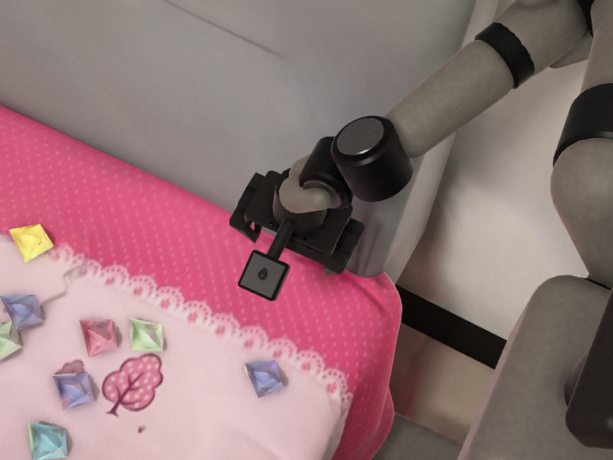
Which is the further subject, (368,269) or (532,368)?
(368,269)

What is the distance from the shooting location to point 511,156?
1378mm

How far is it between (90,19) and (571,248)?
716 mm

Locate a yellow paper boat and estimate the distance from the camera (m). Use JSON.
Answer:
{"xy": [25, 242], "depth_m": 1.342}

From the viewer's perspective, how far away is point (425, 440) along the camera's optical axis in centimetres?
158.2

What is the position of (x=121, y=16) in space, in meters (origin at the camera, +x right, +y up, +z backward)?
(-0.217, 0.251, -1.244)

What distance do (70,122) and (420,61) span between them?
0.529 metres

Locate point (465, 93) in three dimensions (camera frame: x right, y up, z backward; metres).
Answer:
(0.147, 0.126, -0.976)

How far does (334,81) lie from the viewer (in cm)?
115.8

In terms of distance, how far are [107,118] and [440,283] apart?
0.650 meters

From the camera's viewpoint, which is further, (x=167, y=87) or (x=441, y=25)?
(x=167, y=87)

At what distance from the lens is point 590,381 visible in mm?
652

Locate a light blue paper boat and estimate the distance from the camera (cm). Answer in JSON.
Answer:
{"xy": [41, 447], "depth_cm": 124.4}

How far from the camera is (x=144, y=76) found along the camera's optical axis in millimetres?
1277

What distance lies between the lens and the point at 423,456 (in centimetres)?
156.9

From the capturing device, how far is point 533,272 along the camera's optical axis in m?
1.568

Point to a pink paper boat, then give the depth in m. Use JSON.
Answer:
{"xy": [98, 335], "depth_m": 1.280}

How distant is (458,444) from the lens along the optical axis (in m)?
1.594

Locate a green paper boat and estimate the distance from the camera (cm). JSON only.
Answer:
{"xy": [152, 338], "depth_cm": 128.6}

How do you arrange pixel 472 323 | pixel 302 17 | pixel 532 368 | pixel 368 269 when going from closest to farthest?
1. pixel 532 368
2. pixel 302 17
3. pixel 368 269
4. pixel 472 323

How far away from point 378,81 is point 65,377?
1.696 feet
